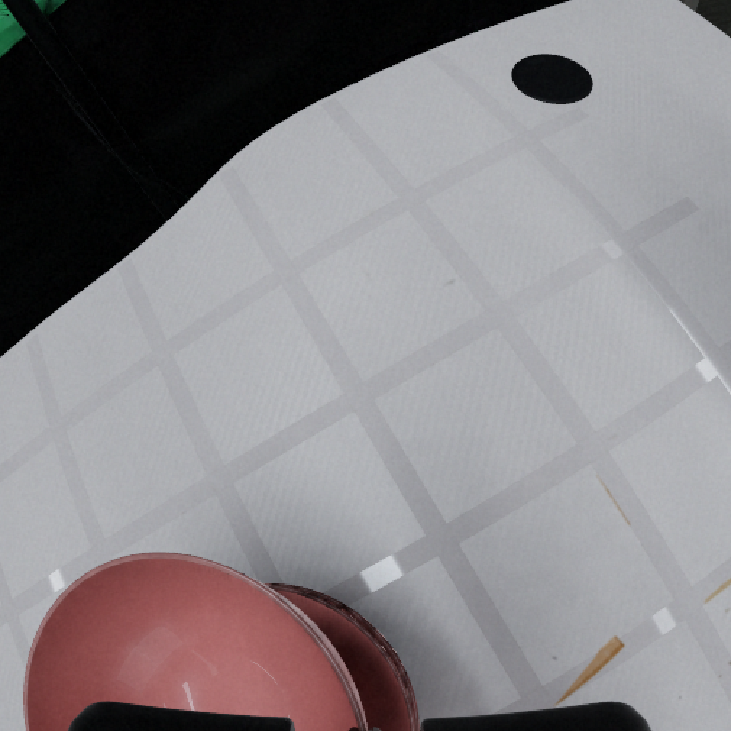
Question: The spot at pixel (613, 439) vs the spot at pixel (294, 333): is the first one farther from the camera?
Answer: nope

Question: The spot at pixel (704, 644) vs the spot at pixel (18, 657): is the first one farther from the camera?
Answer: nope

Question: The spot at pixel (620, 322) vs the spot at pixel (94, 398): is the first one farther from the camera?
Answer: nope

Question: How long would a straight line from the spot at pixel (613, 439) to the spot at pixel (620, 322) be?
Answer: roughly 6.7 centimetres

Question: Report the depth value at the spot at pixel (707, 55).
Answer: roughly 35.4 centimetres

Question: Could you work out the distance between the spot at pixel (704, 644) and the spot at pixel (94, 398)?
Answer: roughly 37.8 centimetres

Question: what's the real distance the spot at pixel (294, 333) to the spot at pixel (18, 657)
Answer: roughly 27.5 centimetres

